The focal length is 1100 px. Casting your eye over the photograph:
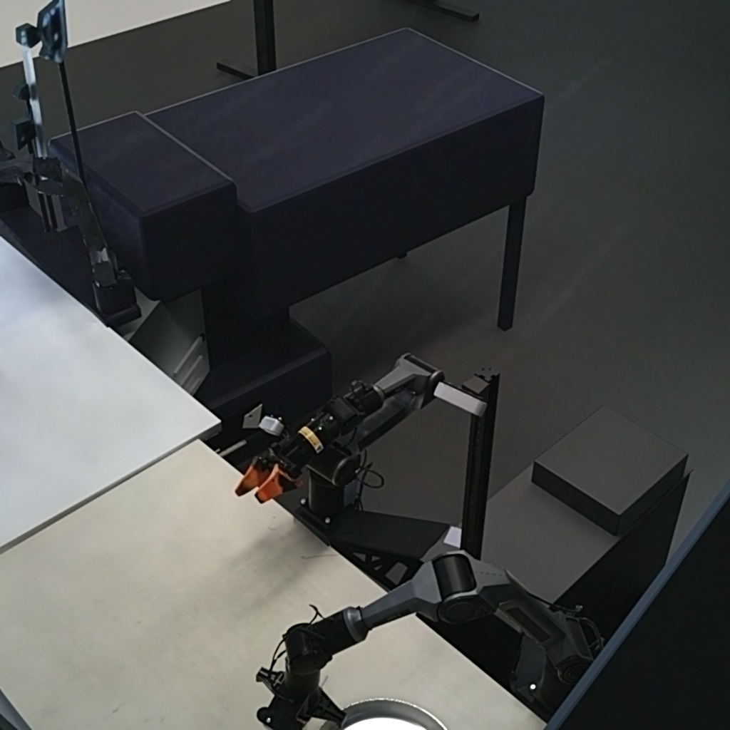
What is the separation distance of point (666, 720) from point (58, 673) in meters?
1.751

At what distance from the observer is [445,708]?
1913 mm

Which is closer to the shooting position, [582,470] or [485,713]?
[485,713]

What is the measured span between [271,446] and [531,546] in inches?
24.48

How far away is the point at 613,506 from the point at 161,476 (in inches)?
37.50

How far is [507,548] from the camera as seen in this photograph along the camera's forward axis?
2302mm

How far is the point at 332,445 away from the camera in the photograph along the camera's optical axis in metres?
2.177

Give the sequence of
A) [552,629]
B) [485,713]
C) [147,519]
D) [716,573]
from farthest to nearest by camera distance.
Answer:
[147,519] > [485,713] > [552,629] > [716,573]

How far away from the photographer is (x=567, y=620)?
1.831 m

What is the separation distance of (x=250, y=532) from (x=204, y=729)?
0.446 m

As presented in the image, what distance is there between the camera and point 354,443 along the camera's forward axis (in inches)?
85.11

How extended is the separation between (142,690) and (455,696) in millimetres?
549

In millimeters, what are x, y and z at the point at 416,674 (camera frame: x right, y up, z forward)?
(92, -550, 1966)

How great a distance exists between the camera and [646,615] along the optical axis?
15.74 inches

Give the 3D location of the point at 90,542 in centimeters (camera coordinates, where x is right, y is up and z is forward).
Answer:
(-54.6, -35.4, 219.8)

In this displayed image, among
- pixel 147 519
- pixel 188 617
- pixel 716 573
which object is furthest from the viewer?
pixel 147 519

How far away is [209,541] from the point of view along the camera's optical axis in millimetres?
2201

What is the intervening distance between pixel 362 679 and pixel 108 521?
0.636 metres

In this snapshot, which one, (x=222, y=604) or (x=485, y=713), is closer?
(x=485, y=713)

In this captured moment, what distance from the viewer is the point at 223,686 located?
1946 mm

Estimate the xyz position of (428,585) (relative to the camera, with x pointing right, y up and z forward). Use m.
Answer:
(0.095, -0.331, 1.656)

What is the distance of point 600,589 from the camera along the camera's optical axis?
7.850ft

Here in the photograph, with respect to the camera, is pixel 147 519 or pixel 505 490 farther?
pixel 505 490
